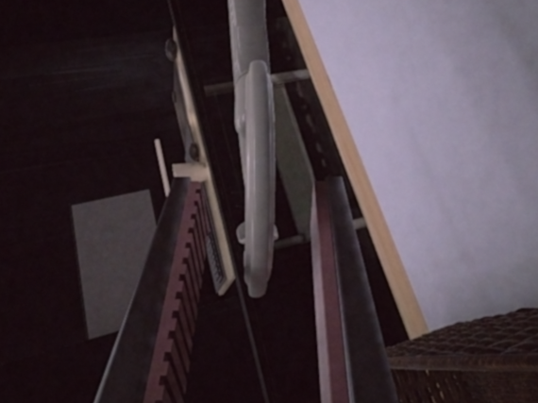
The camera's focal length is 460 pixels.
**What about the surface at column 503, row 107, within 13 cm of the jaw tips? True or false?**
False.

**Measured only along the gripper's pointing direction, how far away from the fingertips is the surface at column 486, row 25? Use centimeters. Reply in plain English.**
To be level with the surface at column 486, row 25, the gripper must still advance 25.6 cm.

**Please find the distance between the surface at column 443, row 59 and the gripper's fingertips. Use centimeters. Reply in plain English.**
The gap from the gripper tips to the surface at column 443, row 59 is around 35.0 cm.

